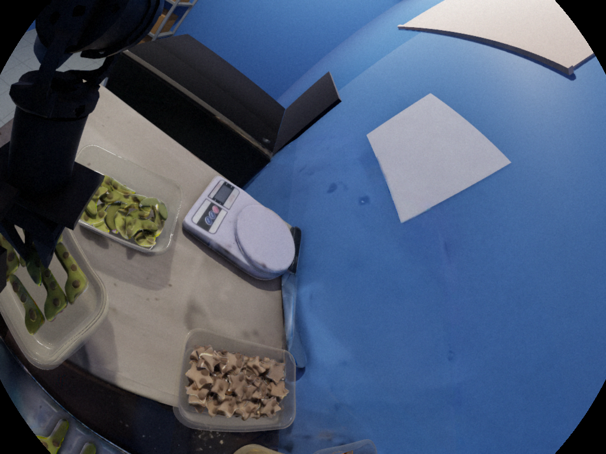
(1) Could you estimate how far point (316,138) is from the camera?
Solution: 835 mm
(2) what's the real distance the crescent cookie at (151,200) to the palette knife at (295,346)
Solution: 335 mm
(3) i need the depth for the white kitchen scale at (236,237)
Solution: 404 mm
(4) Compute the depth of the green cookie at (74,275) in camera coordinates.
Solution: 168 mm
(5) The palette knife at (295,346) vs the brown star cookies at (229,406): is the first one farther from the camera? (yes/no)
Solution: yes
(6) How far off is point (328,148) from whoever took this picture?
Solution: 720 mm
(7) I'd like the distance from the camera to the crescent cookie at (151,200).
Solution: 306 mm
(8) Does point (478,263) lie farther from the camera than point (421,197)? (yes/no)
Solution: no
